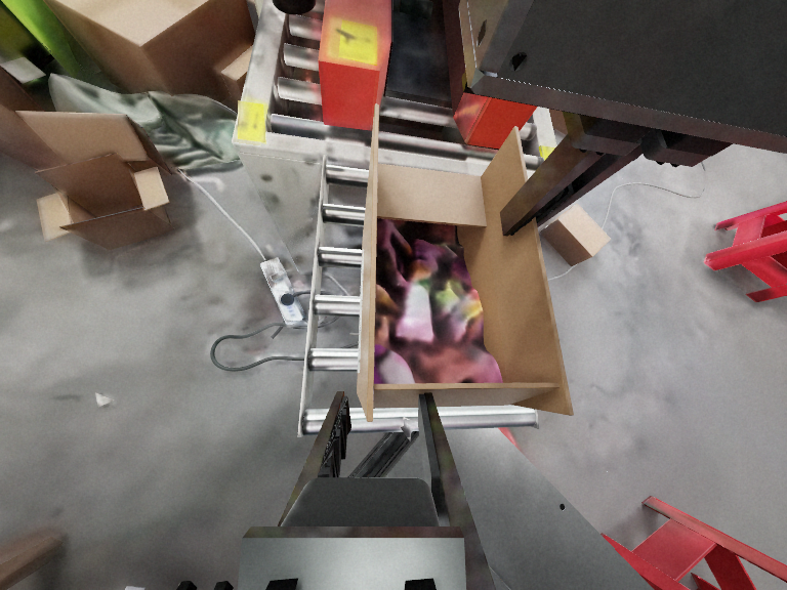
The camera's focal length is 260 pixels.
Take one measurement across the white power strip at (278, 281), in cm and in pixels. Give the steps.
Actual span ~ 23.6 cm
Endpoints: (268, 260), (297, 322)
Span in pixels = sqrt((297 - 268)**2 + (322 - 260)**2) = 68 px
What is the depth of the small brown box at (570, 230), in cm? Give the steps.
Actual span ~ 20.2 cm
Endpoints: (558, 217), (593, 255)
Span in pixels = sqrt((593 - 558)**2 + (255 - 217)**2) = 52 px
Depth = focal length * actual span / span in pixels = 260 * 20.2 / 52 = 101.0 cm
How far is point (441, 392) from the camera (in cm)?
13.5
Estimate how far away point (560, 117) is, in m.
1.272
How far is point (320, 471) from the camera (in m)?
0.090
